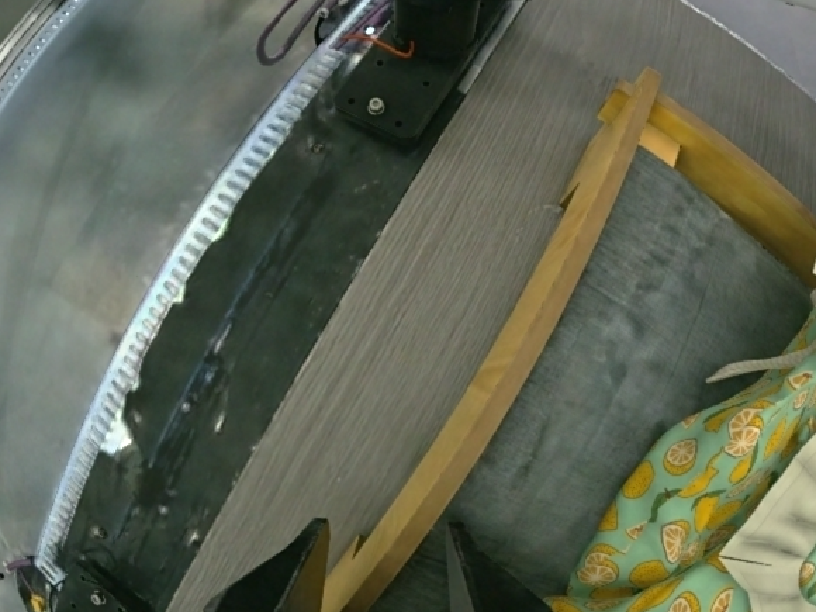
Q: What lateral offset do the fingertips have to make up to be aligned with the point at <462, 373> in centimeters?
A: Right: 4.4 centimetres
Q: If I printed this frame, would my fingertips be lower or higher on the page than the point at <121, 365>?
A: Lower
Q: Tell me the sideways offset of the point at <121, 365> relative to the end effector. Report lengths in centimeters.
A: Left: 20.5 centimetres
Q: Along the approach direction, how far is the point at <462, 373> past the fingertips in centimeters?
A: 10.2 centimetres
